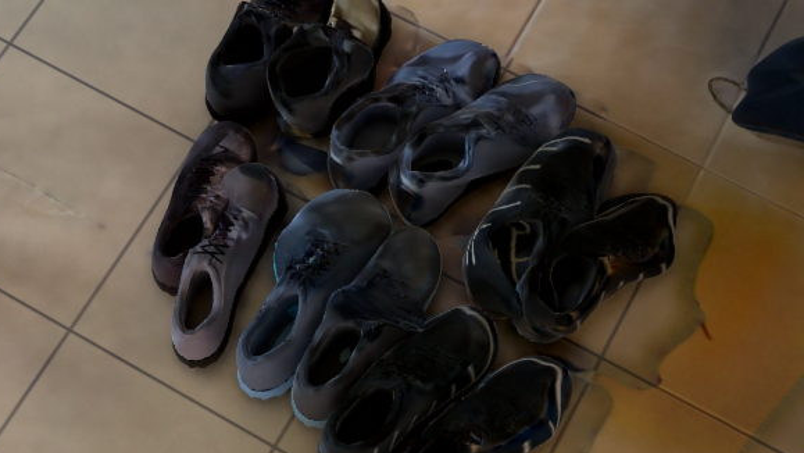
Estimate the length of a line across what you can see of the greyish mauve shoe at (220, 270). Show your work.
Physical size ≈ 26.8 cm
Edge pixels: (179, 361), (268, 167)
Size in the image = √((268 - 179)² + (361 - 167)²) = 213 px
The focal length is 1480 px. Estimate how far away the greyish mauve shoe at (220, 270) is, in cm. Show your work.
Distance = focal length × physical size / size in the image = 1480 × 26.8 / 213 = 186.2 cm
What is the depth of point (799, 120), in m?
1.881
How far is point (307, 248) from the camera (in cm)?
179.8
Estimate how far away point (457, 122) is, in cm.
183.8
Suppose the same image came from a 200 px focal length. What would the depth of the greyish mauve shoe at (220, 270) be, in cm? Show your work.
Distance = focal length × physical size / size in the image = 200 × 26.8 / 213 = 25.2 cm
